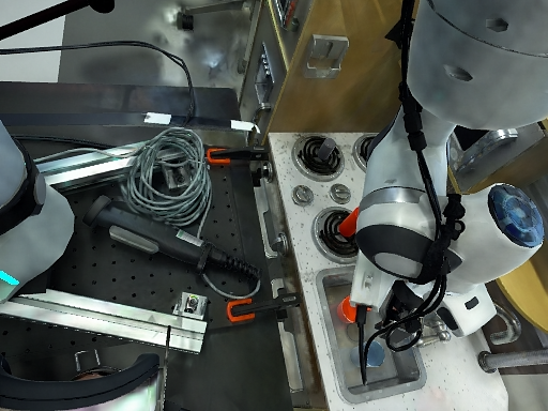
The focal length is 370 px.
how far apart the spot at pixel [335, 307] and the tap lever seen at [444, 339]
(in cm)
The distance is about 22.0 centimetres.
Which has more distance from the camera: the tap lever seen at [444, 339] or the coiled grey cable seen at [167, 140]?
The tap lever sits farther back.
Which object, the spot at pixel [215, 304] or the spot at pixel [16, 15], has more distance to the camera?
The spot at pixel [16, 15] is the more distant one.
Estimate depth: the spot at pixel [64, 361]. (in cm)
About 47.0 centimetres.
Say how much deeper the spot at pixel [169, 34] sits than the spot at pixel [335, 307]. (in cm)
About 92.9 centimetres further away.
